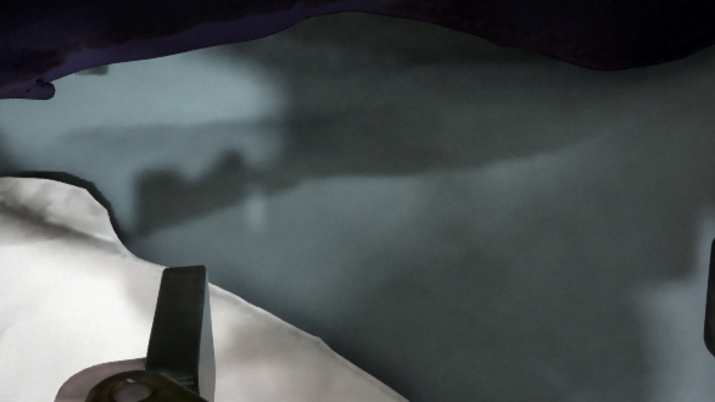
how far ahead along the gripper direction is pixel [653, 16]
~8.9 cm
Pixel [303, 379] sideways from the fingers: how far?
left 2.2 cm
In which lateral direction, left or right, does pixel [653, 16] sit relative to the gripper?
right
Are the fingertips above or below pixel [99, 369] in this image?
above
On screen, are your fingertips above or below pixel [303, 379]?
above
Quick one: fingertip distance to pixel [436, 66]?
~11.6 cm
